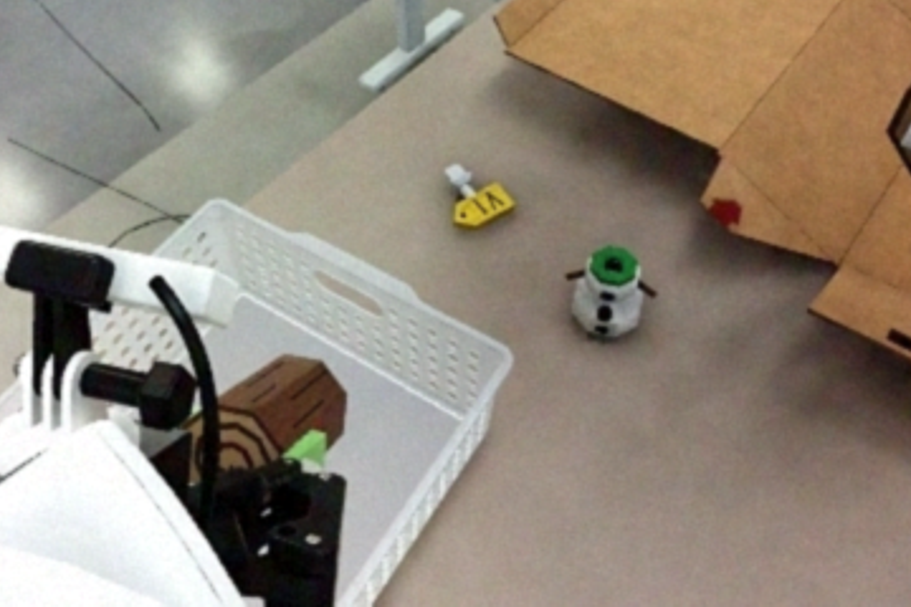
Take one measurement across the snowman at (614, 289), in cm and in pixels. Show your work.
True span ≈ 4.8 cm
Edges: (577, 317), (640, 270)
Span in pixels = √((640 − 577)² + (317 − 270)²) = 79 px
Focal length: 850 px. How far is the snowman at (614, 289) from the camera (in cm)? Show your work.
Distance = focal length × true span / span in pixels = 850 × 4.8 / 79 = 51.6 cm
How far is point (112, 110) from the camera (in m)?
2.182
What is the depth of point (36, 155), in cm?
209.6
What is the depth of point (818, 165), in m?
0.547
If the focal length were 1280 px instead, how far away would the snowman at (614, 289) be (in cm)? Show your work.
Distance = focal length × true span / span in pixels = 1280 × 4.8 / 79 = 77.8 cm
